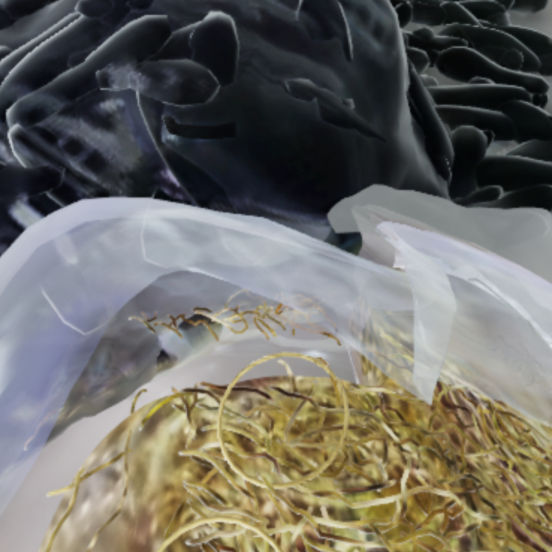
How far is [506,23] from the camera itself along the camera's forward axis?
0.26 meters

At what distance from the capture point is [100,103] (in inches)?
4.72

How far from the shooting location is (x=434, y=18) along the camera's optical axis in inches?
10.42

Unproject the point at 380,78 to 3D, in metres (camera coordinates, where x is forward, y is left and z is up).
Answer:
(0.141, -0.039, 0.074)

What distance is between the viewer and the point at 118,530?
8.3 centimetres

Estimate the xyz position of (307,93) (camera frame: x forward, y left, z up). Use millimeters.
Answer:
(118, -10, 58)

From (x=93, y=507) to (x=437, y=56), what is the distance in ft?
0.95

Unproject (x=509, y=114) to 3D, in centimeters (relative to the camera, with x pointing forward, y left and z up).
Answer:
(21.6, -13.1, 9.2)

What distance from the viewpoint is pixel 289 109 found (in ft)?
0.37

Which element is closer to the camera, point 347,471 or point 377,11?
point 347,471

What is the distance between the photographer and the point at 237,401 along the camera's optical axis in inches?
3.75

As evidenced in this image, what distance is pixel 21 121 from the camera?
11.9 centimetres

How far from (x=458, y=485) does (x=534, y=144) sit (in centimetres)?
19.0

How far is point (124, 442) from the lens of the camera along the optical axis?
9.3 cm

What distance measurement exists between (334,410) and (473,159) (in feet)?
0.54

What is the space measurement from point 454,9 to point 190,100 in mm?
252

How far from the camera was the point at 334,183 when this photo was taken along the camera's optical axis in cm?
12.2

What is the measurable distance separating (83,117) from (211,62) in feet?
0.15

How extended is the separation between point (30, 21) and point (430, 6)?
9.89 inches
